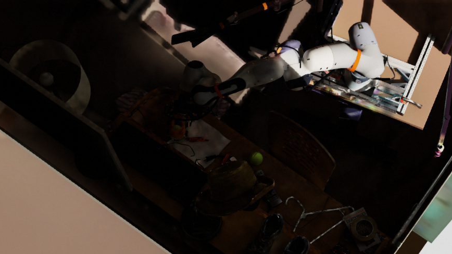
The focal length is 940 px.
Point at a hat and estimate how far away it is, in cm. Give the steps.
Location: (235, 178)
Opposite edges: (196, 208), (254, 173)
Span in pixels = sqrt((254 - 196)^2 + (208 - 173)^2) = 68 px
Physical span: about 25.9 cm
Depth = focal length * physical span / span in pixels = 940 * 25.9 / 68 = 358.0 cm
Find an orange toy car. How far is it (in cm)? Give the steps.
Location: (173, 130)
Opposite edges: (167, 130), (187, 131)
Span in pixels = sqrt((187 - 167)^2 + (131 - 130)^2) = 20 px
Physical span: about 9.5 cm
Depth = focal length * physical span / span in pixels = 940 * 9.5 / 20 = 446.5 cm
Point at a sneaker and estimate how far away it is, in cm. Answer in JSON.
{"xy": [260, 253], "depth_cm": 378.7}
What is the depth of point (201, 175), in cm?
391.6
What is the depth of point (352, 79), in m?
4.32
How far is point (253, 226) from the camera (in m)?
3.88
